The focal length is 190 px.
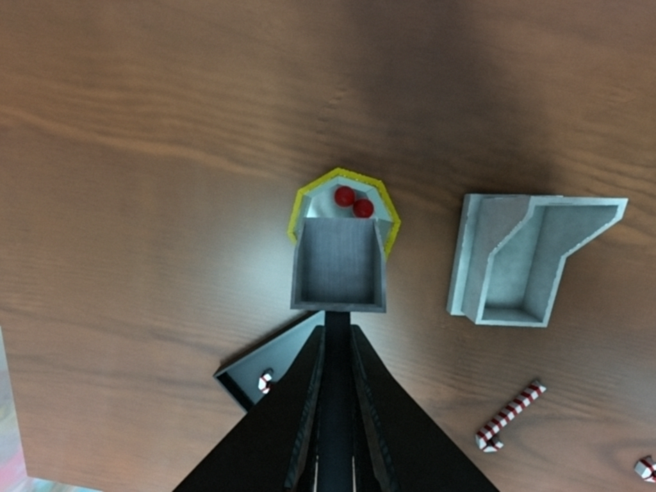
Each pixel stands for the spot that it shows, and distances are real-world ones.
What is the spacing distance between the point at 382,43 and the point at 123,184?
0.255 m

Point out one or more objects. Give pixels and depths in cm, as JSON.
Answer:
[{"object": "container", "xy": [497, 274], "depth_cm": 17.1}, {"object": "cane", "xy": [498, 422], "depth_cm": 20.6}, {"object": "scoop", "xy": [332, 264], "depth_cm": 10.9}]

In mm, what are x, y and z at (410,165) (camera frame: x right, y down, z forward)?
(71, -69, 165)

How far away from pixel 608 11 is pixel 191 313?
0.428 metres

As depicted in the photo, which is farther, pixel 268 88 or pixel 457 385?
pixel 457 385

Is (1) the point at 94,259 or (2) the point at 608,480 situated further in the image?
(2) the point at 608,480

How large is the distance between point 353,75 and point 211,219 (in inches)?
6.86

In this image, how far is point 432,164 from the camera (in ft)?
0.538

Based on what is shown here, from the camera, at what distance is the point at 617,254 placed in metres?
0.172

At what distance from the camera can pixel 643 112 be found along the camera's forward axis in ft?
0.493

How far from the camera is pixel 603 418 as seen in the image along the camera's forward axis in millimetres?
207

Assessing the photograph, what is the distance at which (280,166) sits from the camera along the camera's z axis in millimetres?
170

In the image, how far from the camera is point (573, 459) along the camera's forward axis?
0.219 metres

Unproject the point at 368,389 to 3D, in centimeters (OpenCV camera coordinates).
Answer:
(1.0, 3.5, 4.7)

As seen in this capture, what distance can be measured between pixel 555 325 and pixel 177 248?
14.93 inches

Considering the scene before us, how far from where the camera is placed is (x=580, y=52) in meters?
0.144

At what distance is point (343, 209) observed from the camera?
0.549 feet

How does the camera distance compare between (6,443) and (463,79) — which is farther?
(6,443)
